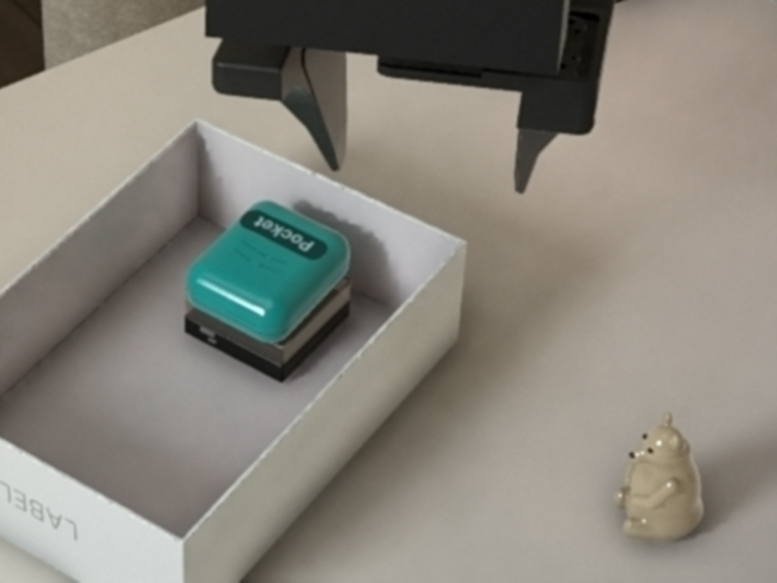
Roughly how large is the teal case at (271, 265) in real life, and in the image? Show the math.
Actual size ≈ 4.9 cm
Opposite edges: (221, 319), (314, 220)
Size in pixels = sqrt((314 - 221)^2 + (319 - 220)^2) = 136 px
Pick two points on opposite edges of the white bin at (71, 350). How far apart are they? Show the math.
Actual size ≈ 12.5 cm
Opposite edges: (55, 242), (324, 485)
Size in pixels = sqrt((324 - 55)^2 + (485 - 242)^2) = 363 px
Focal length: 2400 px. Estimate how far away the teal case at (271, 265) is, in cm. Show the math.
Depth = focal length * actual size / size in pixels = 2400 * 4.9 / 136 = 86.5 cm
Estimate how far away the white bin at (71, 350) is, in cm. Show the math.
Depth = focal length * actual size / size in pixels = 2400 * 12.5 / 363 = 82.6 cm
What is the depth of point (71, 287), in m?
0.838
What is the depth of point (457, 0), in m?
0.595
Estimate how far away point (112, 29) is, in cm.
123.5
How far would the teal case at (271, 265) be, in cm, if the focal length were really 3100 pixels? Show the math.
Depth = focal length * actual size / size in pixels = 3100 * 4.9 / 136 = 111.7 cm
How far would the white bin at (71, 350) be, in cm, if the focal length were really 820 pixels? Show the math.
Depth = focal length * actual size / size in pixels = 820 * 12.5 / 363 = 28.2 cm
